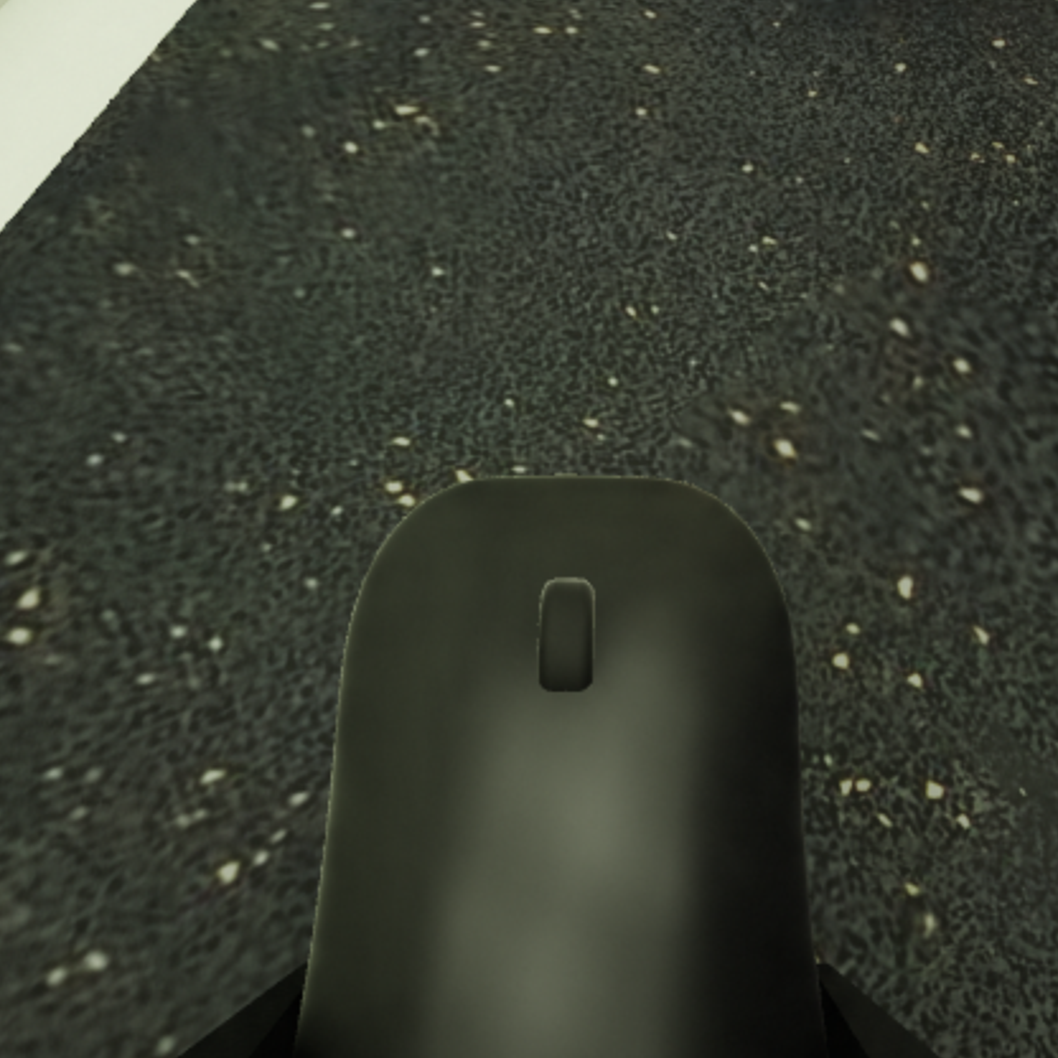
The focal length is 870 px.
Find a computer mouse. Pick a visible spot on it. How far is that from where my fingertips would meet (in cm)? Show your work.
Where the fingertips would meet: pixel (566, 990), depth ≈ 11.7 cm
Computer mouse: pixel (616, 982), depth ≈ 9.0 cm
Ahead = object depth − fingertip depth = 9.0 − 11.7 = -2.7 cm
Right of the fingertips ≈ 0.6 cm
Down from the fingertips ≈ -1.8 cm
Distance = √(ahead² + right² + down²) = √((-2.7)² + 0.6² + (-1.8)²) = 3.3 cm
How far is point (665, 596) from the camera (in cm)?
11.9
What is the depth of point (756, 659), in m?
0.117
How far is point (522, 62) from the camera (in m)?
0.374
